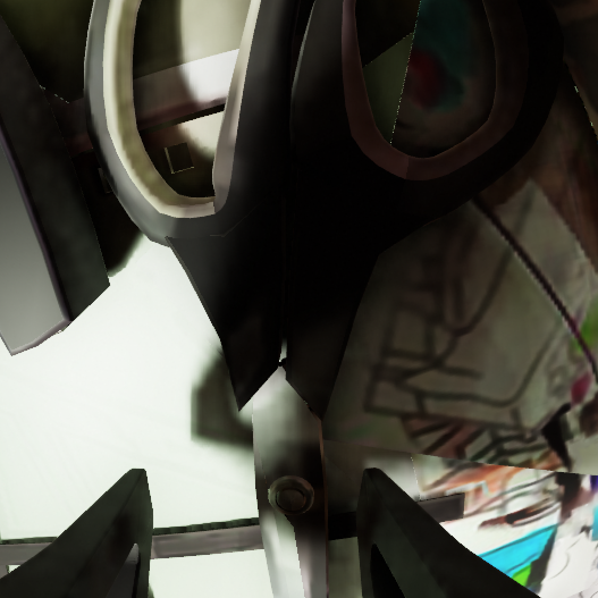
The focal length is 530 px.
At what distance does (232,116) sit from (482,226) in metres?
0.052

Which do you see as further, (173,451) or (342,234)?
(173,451)

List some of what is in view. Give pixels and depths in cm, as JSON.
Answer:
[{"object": "black handled scissors", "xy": [361, 196], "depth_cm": 8.3}]

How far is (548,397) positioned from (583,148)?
0.056 meters

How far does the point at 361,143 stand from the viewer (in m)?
0.081

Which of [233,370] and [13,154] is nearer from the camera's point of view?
[13,154]

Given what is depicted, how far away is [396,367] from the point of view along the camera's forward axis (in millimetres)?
109

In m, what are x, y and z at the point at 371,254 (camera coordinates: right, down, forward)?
(0.012, -0.007, 0.086)

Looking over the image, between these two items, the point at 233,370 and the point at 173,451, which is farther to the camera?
the point at 173,451

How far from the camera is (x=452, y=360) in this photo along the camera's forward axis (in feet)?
0.357

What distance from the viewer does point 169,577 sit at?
129 mm

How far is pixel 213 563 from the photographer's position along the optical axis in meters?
0.128

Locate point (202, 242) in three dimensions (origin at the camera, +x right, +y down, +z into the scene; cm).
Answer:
(-1.6, -1.0, 8.7)

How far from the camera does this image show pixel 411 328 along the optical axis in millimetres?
106

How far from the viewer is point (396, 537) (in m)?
0.074

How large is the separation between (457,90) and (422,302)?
0.138ft

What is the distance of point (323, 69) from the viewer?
0.256ft
